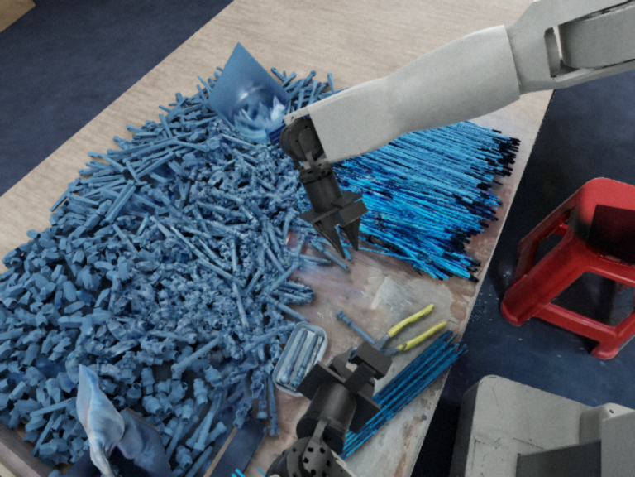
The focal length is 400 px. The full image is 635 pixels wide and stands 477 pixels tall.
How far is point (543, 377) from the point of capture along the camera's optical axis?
1.412 metres

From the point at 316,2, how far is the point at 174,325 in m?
1.199

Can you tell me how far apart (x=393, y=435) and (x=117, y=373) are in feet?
1.494

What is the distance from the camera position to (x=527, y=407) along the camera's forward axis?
1140 millimetres

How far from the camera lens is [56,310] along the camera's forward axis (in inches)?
28.76

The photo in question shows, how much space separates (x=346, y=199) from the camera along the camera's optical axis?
0.630m

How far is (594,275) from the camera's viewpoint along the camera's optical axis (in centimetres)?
160.6

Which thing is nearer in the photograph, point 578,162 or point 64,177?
point 64,177

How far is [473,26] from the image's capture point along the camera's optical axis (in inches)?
49.15

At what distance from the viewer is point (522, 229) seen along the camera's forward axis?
1.737 meters

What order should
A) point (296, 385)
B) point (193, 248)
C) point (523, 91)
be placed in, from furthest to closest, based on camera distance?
1. point (193, 248)
2. point (296, 385)
3. point (523, 91)

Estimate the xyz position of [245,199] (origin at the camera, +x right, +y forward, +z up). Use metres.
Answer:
(-0.152, 0.841, 0.081)

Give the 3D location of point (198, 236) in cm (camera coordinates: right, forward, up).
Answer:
(-24.2, 81.6, 0.4)

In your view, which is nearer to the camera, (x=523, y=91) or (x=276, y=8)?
(x=523, y=91)

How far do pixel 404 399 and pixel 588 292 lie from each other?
1.283 metres

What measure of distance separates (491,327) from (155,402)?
127.2 centimetres

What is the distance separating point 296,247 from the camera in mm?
838
